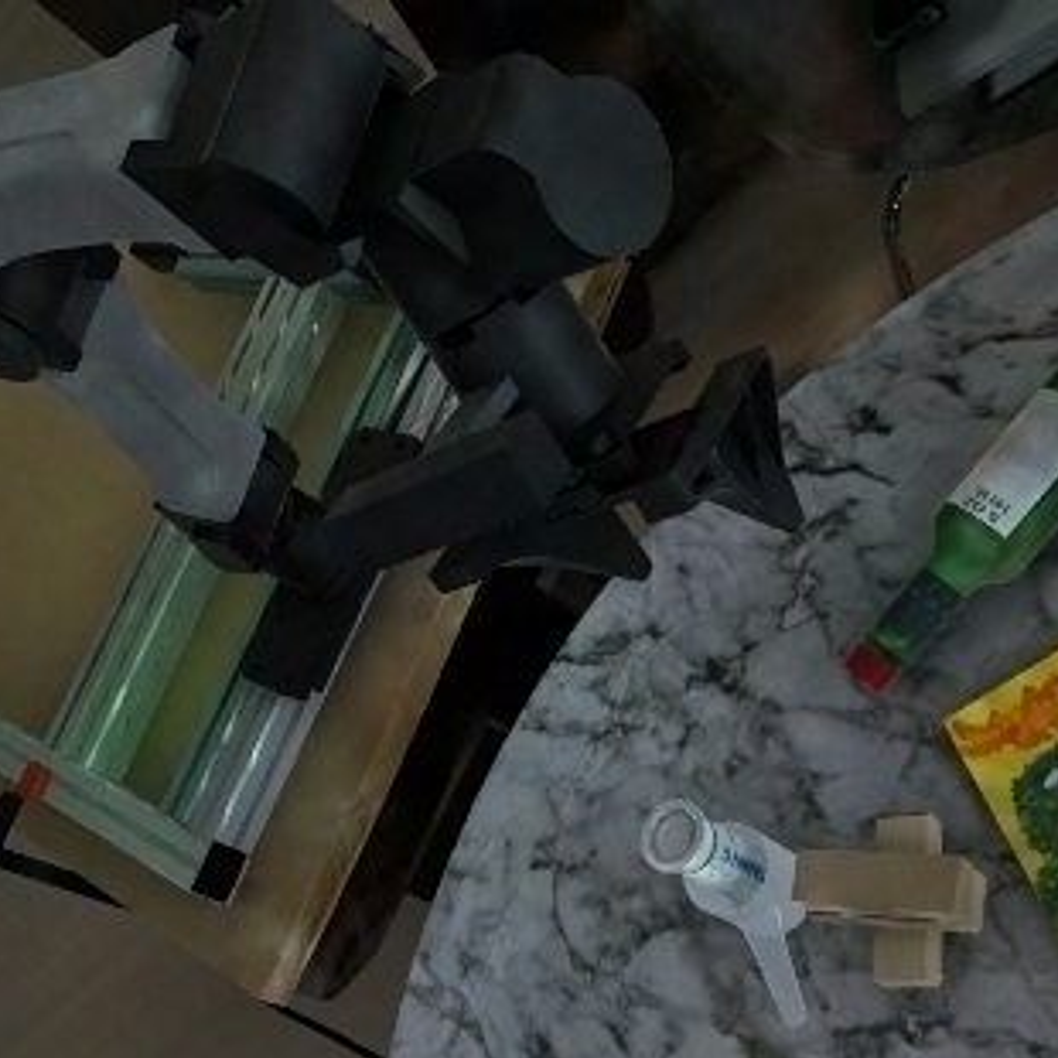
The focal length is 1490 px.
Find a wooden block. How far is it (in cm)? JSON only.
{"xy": [902, 882], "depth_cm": 63.3}
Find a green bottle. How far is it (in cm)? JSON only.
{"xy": [1052, 445], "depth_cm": 67.9}
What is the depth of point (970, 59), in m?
1.216
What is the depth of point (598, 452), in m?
0.530
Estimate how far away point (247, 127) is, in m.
0.481
